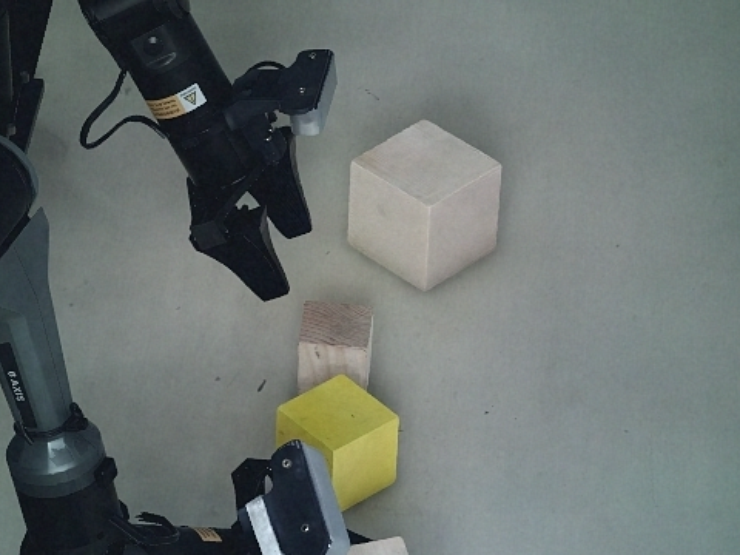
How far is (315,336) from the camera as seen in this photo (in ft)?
8.405

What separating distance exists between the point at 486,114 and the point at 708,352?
0.331 metres

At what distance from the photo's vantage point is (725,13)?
300.2 cm

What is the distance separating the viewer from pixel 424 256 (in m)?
2.669

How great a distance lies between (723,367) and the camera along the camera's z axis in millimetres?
2632

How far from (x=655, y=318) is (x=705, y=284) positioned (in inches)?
2.29

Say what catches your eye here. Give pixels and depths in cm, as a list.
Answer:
- largest pale wooden cube (438, 202): 264.6 cm

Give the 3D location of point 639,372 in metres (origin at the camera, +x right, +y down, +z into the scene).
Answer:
(0.194, 0.069, 2.624)

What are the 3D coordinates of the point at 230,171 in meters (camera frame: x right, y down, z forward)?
(-0.095, -0.072, 2.480)

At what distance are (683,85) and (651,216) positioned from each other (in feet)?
0.596

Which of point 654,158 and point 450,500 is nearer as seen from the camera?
point 450,500

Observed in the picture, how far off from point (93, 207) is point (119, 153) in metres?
0.073

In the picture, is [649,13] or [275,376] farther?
[649,13]

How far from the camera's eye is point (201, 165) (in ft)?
8.138

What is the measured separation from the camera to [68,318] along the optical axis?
2.650 m

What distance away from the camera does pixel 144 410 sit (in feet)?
8.432

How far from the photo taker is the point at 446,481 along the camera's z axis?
2521 millimetres

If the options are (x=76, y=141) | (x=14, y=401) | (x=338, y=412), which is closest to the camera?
(x=14, y=401)
